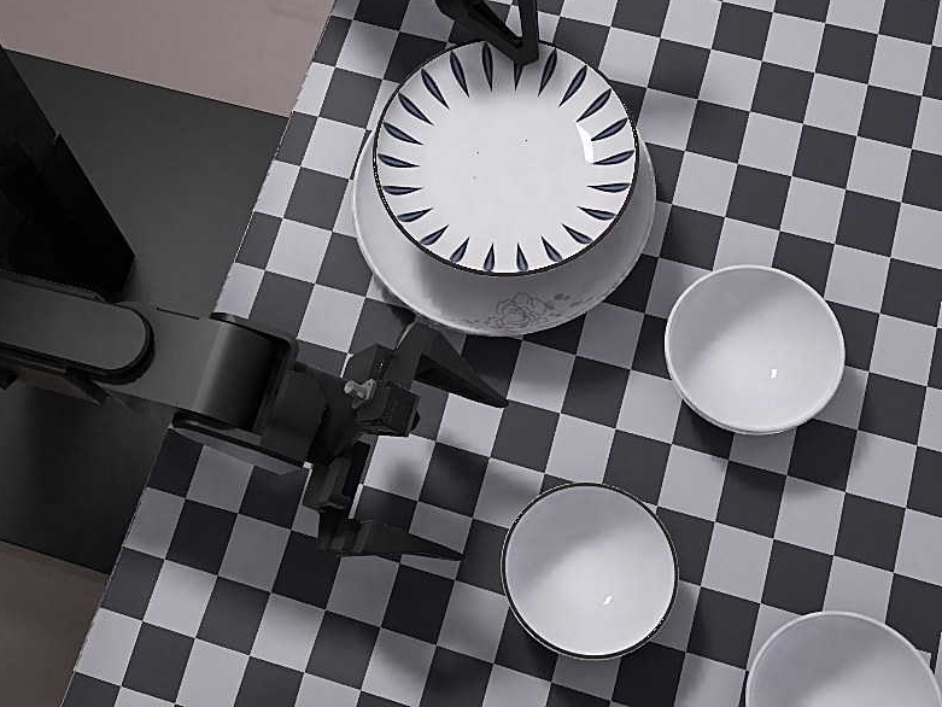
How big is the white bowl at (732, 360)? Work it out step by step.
Physical size ≈ 11.6 cm
Edge pixels: (664, 349), (844, 349)
Apparent size = 844 - 664 = 180 px
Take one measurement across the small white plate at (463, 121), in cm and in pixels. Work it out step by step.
Physical size ≈ 17.9 cm
Edge pixels: (372, 158), (639, 158)
Apparent size = 639 - 372 = 267 px
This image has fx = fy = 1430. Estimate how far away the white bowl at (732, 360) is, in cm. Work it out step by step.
Depth = focal length · physical size / apparent size = 1430 · 11.6 / 180 = 92.2 cm
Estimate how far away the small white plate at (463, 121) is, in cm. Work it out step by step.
Depth = focal length · physical size / apparent size = 1430 · 17.9 / 267 = 95.9 cm
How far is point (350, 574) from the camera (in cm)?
98.4
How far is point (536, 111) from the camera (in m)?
1.00
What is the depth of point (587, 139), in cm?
98.8
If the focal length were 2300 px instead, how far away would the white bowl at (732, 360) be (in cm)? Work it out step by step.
Depth = focal length · physical size / apparent size = 2300 · 11.6 / 180 = 148.2 cm
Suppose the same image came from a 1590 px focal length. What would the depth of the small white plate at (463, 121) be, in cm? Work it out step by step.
Depth = focal length · physical size / apparent size = 1590 · 17.9 / 267 = 106.6 cm
